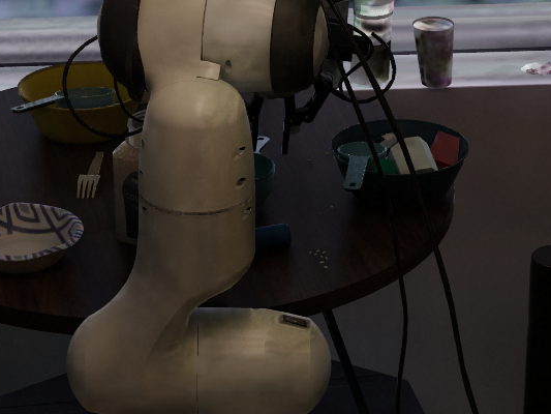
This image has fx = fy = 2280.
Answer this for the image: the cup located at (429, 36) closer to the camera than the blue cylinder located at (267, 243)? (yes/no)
no
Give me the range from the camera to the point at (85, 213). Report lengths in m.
Seen from the camera, the point at (85, 213) lies at a depth of 2.87 metres.
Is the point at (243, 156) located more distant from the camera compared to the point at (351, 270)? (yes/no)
no
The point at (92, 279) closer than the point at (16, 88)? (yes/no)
yes
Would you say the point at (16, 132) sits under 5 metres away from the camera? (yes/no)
yes
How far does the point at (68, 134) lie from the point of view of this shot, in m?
The depth of the point at (68, 134) is 3.04 metres.
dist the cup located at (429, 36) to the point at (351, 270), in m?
The distance of the cup located at (429, 36) from the point at (351, 270) is about 1.03 metres.
